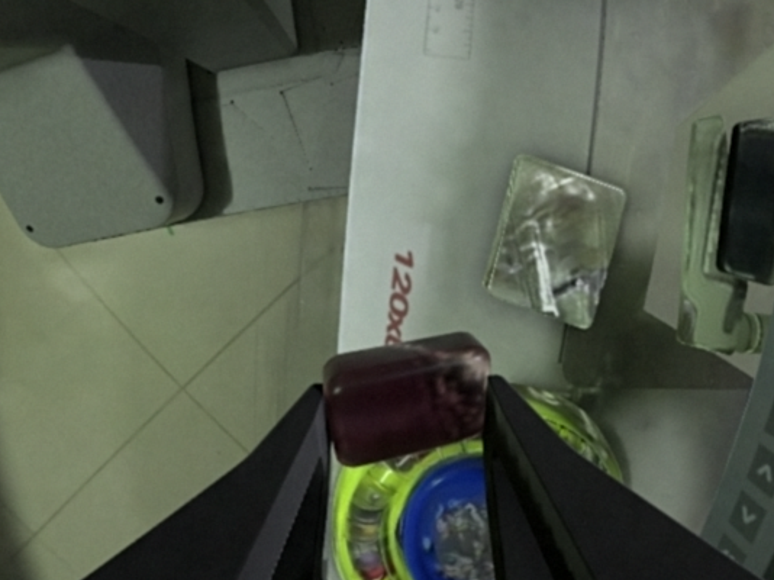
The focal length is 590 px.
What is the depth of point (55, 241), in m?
0.62
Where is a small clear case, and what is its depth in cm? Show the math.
Pixel: (545, 213)
Opposite edges: (534, 311), (573, 171)
Span in pixels = √((573 - 534)² + (311 - 171)²) = 145 px
Actual span ≈ 6.5 cm
Depth = focal length × actual span / span in pixels = 590 × 6.5 / 145 = 26.4 cm
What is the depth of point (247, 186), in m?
0.73
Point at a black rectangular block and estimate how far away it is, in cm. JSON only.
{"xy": [750, 219], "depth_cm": 14.5}
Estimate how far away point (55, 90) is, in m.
0.50
